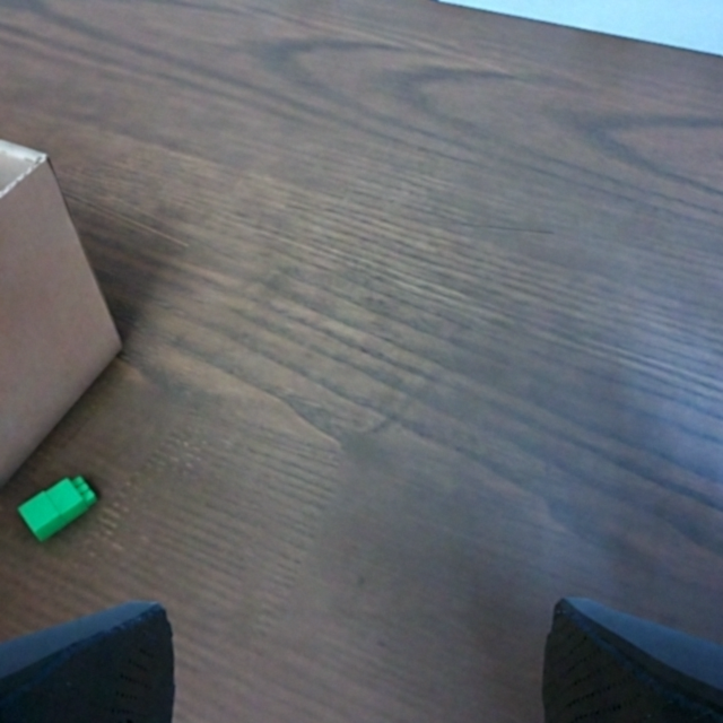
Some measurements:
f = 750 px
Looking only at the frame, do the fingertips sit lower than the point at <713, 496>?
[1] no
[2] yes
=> [2]
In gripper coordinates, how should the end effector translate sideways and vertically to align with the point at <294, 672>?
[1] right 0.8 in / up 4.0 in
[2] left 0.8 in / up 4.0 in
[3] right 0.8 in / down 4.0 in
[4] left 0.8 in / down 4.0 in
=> [4]
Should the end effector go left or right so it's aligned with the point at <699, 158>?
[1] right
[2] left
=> [1]
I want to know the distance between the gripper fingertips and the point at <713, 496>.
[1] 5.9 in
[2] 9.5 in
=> [2]
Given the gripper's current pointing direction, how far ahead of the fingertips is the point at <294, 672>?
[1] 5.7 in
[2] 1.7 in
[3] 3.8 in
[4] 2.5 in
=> [1]
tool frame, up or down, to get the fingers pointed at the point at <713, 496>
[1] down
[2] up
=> [1]
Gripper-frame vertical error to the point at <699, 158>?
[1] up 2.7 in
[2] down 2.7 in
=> [1]
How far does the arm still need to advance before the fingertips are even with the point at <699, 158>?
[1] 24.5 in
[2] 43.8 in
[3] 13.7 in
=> [3]
